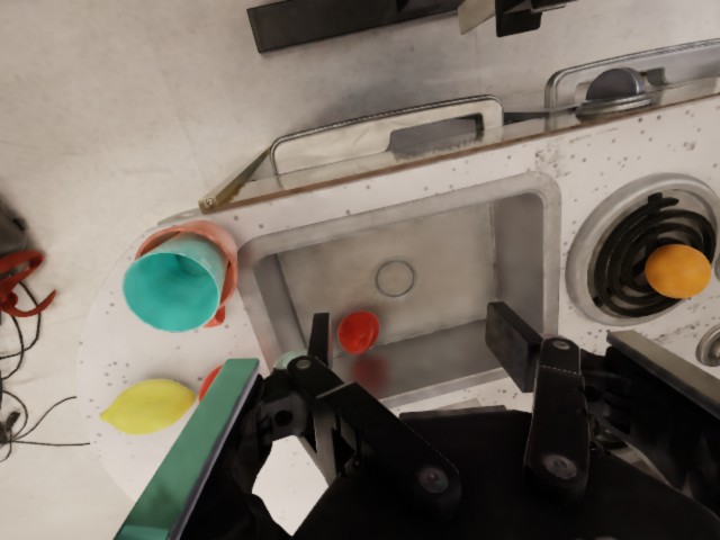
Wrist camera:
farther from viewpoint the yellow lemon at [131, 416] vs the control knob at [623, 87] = control knob
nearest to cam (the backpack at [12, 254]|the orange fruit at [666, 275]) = orange fruit
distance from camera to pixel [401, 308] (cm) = 37.9
